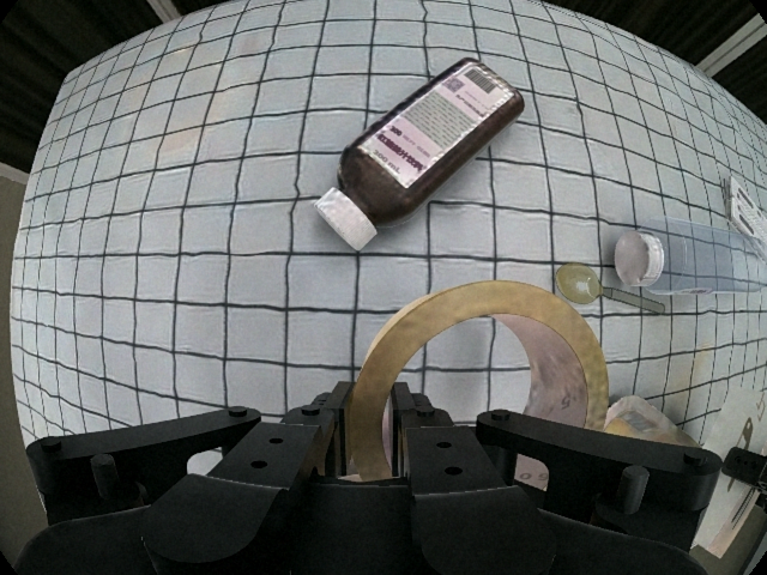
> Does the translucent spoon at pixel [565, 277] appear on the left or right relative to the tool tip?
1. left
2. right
2. right
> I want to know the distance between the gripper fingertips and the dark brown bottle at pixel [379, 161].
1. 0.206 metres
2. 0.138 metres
2. 0.138 metres
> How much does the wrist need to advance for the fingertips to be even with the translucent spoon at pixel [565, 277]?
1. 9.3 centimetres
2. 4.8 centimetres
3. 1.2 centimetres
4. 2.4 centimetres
1. 9.3 centimetres
